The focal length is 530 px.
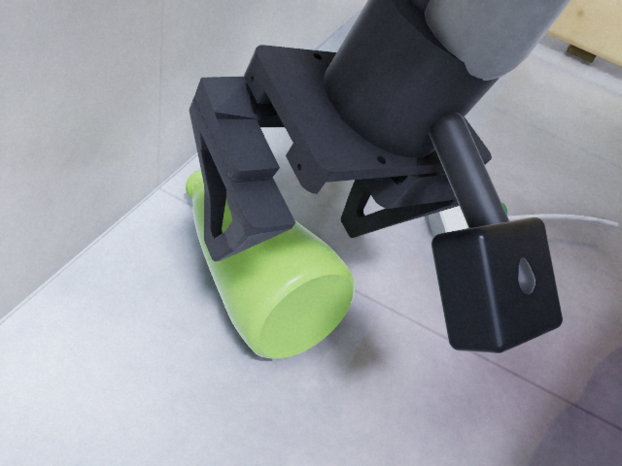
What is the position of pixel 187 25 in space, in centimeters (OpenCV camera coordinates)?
(-7.7, -12.9, 33.2)

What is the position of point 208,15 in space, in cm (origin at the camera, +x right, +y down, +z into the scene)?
(-6.7, -14.3, 35.0)

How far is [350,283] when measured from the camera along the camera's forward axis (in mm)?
300

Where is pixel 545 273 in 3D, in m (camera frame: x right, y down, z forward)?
(0.084, 0.014, 0.190)

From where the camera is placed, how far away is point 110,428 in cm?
26.8

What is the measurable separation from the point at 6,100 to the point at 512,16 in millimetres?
203

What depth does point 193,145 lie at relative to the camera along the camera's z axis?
418mm

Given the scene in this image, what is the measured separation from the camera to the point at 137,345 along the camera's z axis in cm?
30.3

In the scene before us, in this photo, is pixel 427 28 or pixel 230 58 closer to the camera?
pixel 427 28

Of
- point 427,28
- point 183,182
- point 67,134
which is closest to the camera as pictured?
point 427,28

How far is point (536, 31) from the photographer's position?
158 mm

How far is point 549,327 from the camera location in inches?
7.41

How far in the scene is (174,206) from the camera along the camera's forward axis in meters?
0.385

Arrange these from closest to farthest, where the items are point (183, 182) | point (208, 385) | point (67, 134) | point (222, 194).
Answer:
point (222, 194)
point (67, 134)
point (208, 385)
point (183, 182)

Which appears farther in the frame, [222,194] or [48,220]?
[48,220]

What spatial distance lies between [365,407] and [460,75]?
0.667 ft

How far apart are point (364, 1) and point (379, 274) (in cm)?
48.0

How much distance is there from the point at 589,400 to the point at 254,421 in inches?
8.89

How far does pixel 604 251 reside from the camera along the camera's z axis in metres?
0.473

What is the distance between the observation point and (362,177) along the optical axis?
199mm

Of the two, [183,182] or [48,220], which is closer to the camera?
[48,220]

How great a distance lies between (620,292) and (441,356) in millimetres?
195

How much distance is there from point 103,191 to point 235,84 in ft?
0.508
